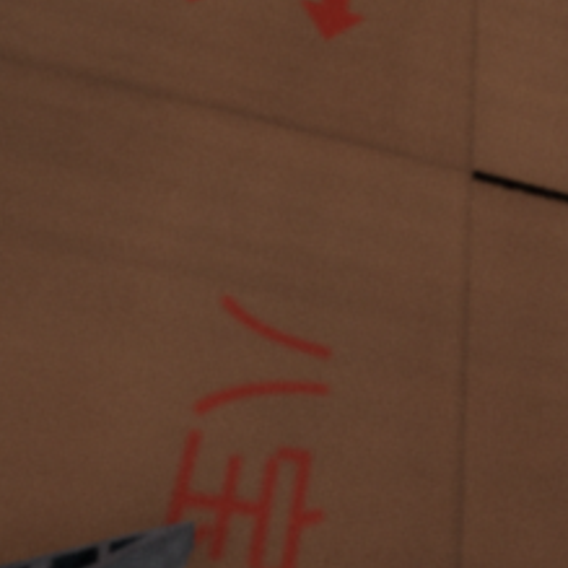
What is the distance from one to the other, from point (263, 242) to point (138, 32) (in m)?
0.076

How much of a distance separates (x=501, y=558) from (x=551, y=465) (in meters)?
0.025

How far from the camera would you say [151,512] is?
0.150 m

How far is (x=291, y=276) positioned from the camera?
0.183m

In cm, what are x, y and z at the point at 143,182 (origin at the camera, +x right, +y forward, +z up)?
(-3.2, 19.3, 2.4)

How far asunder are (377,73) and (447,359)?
96 mm

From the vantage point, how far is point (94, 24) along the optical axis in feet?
0.721

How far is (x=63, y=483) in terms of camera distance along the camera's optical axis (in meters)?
0.151

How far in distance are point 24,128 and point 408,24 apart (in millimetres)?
120

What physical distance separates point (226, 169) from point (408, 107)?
0.196 feet

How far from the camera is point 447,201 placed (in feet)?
0.668

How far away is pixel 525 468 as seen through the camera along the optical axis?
16.3 centimetres

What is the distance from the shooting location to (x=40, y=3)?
221 mm

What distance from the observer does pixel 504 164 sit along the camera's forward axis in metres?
0.215

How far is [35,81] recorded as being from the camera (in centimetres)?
20.5

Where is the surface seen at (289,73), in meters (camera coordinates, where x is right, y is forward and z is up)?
(0.003, 0.221, 0.060)

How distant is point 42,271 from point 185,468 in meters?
0.054

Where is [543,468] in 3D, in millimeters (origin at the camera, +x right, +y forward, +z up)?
(58, 164, -41)
